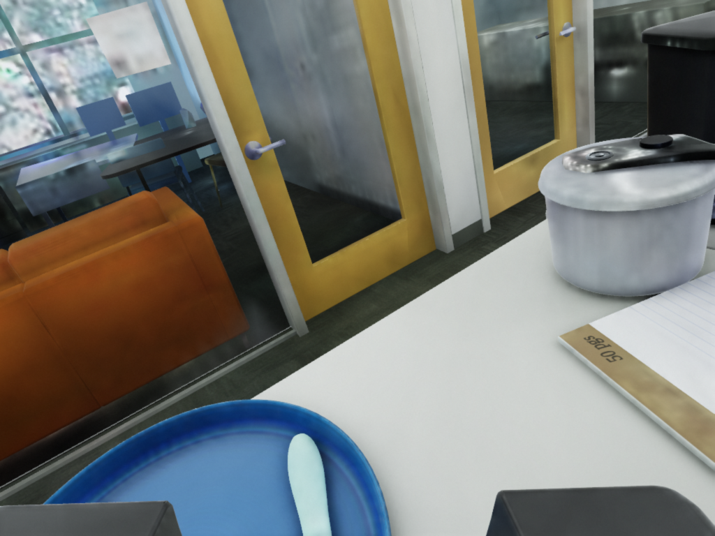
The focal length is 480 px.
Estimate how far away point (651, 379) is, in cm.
29.8
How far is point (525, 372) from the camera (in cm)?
33.7
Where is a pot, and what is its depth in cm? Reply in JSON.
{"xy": [674, 161], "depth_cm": 35.1}
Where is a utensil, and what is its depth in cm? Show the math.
Location: (306, 483)
Edges: (291, 487), (325, 483)
Size in pixels = √((325 − 291)² + (487 − 483)²) = 34 px
Actual size ≈ 2.1 cm
Distance = focal length × actual size / size in pixels = 480 × 2.1 / 34 = 29.6 cm
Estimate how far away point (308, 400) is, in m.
0.368
